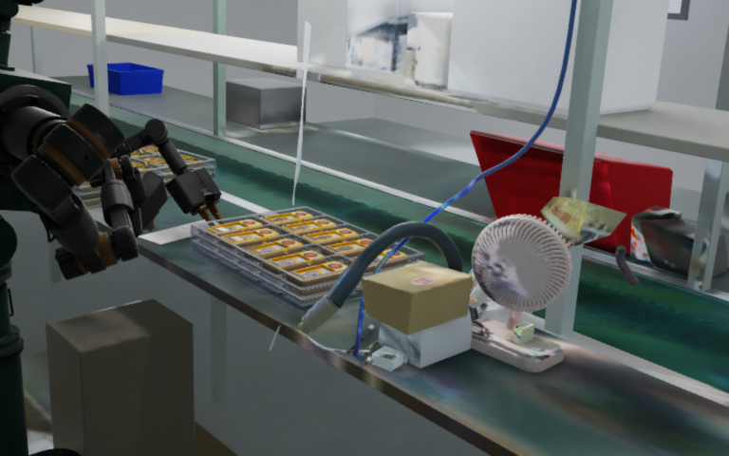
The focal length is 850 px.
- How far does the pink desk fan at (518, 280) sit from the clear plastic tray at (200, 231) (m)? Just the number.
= 0.88
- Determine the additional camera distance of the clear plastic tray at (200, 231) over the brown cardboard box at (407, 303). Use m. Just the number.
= 0.64
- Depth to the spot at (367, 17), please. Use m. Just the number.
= 2.14
